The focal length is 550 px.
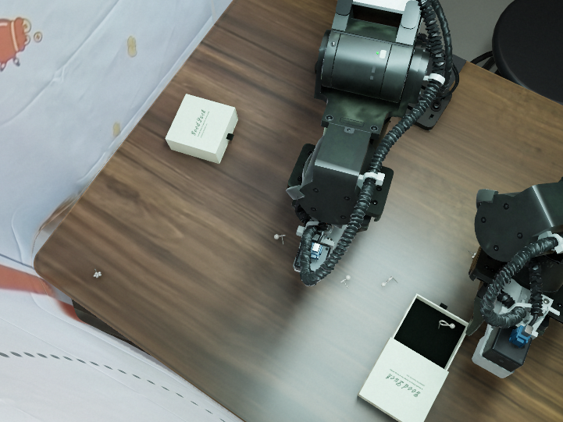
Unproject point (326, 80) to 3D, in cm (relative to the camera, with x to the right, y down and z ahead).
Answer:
(3.6, -10.6, 44.8)

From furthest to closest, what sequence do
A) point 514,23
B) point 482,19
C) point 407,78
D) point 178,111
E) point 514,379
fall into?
point 482,19, point 514,23, point 178,111, point 514,379, point 407,78

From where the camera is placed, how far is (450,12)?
1752 mm

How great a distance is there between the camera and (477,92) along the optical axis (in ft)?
2.666

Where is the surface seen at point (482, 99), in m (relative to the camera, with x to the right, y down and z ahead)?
(0.296, -0.164, 0.808)

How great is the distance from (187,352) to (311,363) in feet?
0.530

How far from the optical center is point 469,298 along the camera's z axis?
0.711 m

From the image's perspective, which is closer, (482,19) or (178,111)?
(178,111)

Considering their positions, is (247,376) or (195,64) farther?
(195,64)

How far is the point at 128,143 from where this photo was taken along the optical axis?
818mm

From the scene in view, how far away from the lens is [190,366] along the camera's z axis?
70.2cm

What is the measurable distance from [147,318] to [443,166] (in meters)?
0.457

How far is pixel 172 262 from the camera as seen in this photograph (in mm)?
750

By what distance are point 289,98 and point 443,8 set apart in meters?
1.163

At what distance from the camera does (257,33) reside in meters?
0.872

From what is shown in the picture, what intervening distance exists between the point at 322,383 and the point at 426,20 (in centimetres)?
45.3

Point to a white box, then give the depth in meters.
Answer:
(411,343), 0.676 meters

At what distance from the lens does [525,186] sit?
29.86 inches
